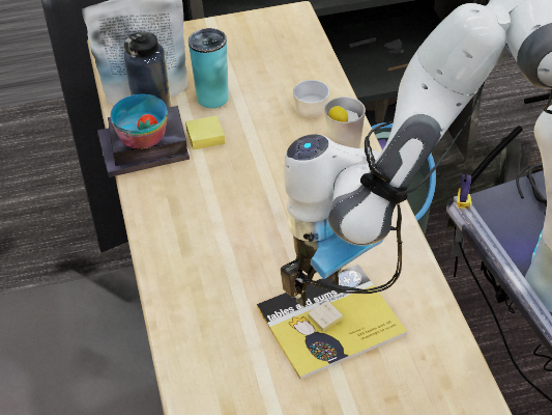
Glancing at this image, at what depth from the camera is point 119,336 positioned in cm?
323.1

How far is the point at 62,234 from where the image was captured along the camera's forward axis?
356.6 cm

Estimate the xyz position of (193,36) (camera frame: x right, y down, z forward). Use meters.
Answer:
(-0.190, -0.391, 2.327)

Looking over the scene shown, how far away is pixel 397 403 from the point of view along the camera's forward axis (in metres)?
1.816

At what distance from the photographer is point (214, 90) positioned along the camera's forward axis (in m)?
2.367

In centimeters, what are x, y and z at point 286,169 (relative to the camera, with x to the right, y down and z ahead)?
(1.7, -6.2, 167.2)

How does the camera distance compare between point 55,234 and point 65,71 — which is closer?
point 65,71

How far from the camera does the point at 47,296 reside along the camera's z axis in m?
3.366

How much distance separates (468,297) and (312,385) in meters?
1.543

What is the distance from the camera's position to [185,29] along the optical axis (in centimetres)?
263.9

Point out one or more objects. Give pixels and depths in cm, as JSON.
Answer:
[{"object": "dark rectangular block", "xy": [105, 139], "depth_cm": 231.9}, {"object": "low light gray container", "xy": [304, 97], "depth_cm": 242.2}, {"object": "teal tumbler", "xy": [207, 50], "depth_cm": 228.0}, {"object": "black box", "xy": [172, 135], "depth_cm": 226.3}]

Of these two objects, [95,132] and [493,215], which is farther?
[95,132]

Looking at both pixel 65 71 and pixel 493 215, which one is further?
pixel 65 71

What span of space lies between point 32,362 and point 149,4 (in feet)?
4.518

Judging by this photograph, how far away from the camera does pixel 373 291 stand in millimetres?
1774

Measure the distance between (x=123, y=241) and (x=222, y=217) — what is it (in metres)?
1.340

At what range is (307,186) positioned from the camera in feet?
5.447

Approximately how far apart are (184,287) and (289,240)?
0.243 meters
